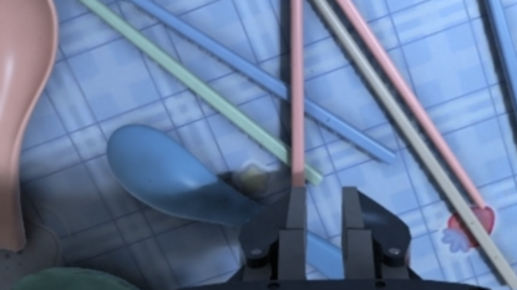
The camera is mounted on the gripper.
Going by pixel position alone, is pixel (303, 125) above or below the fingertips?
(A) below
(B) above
(B)
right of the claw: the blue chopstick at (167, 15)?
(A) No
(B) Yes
(A)
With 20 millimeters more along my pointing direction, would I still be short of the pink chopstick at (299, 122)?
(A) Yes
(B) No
(A)
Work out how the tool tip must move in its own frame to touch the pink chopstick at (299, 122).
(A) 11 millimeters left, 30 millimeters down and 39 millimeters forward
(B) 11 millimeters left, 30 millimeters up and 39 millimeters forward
(B)
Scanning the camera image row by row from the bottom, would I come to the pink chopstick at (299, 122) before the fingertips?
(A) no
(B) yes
(A)
